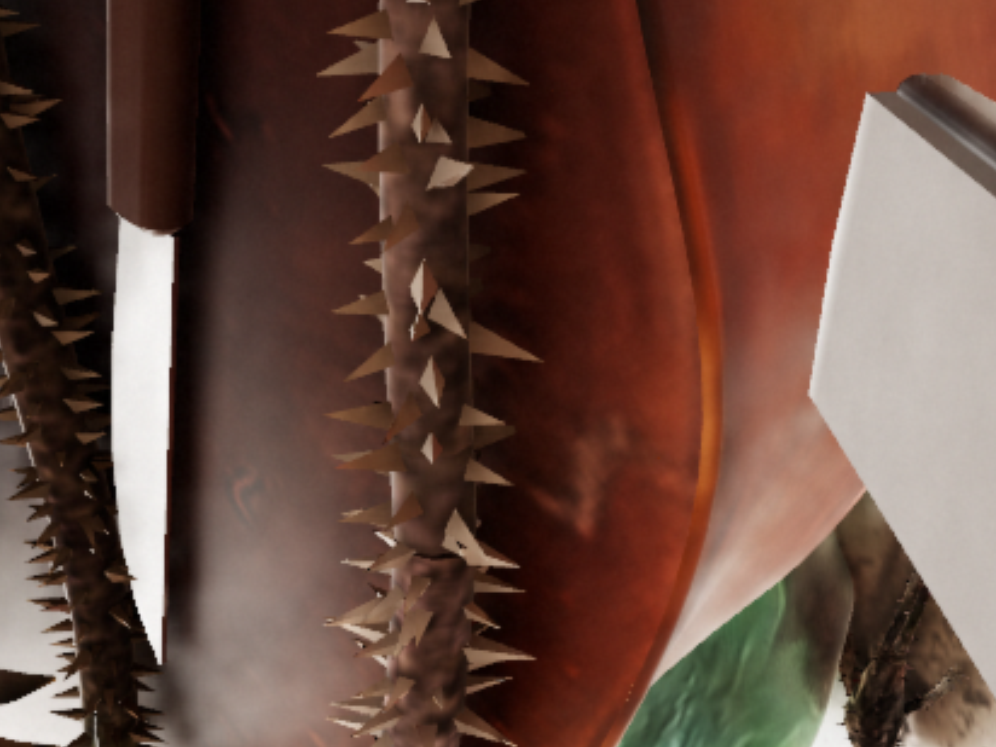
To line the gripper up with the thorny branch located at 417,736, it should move 0.6 cm right and 12.6 cm down.
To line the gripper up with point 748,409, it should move 5.6 cm right and 5.8 cm down.
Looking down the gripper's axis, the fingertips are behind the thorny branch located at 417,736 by 7.7 cm.
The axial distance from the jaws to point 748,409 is 7.6 cm.
